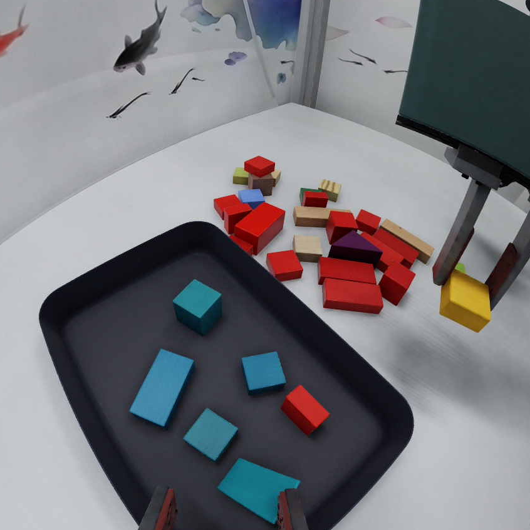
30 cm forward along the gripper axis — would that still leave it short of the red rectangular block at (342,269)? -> no
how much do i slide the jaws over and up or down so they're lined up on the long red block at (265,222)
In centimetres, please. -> right: 3.2 cm; up: 16.1 cm
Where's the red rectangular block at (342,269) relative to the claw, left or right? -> right
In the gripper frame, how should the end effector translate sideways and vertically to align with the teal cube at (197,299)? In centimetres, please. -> left: 3.0 cm; up: 8.4 cm
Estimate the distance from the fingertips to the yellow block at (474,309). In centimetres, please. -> approximately 16.0 cm
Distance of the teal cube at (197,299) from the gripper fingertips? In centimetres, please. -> approximately 16.2 cm
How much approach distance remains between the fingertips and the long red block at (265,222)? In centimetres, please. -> approximately 21.0 cm
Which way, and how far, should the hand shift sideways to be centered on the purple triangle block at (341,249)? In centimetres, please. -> right: 11.0 cm
